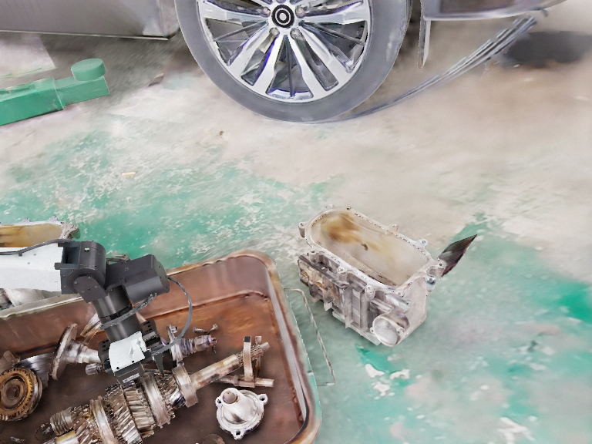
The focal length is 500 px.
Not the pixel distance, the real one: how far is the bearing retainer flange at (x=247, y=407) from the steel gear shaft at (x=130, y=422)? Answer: 184 mm
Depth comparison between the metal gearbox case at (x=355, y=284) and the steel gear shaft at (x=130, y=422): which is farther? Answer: the metal gearbox case
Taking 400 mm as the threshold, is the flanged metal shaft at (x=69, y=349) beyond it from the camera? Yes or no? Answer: yes
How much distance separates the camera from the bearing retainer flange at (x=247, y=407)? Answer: 837 mm
